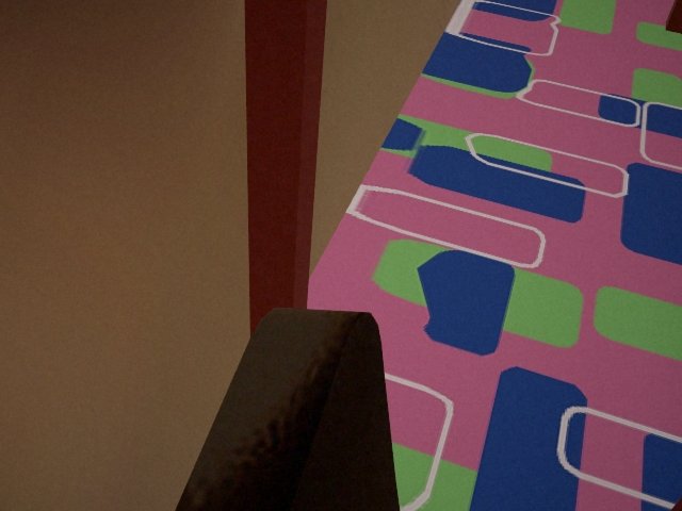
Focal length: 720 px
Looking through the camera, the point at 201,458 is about 0.209 metres away.
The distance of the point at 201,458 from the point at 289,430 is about 0.028 metres.
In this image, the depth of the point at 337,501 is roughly 0.224 metres.
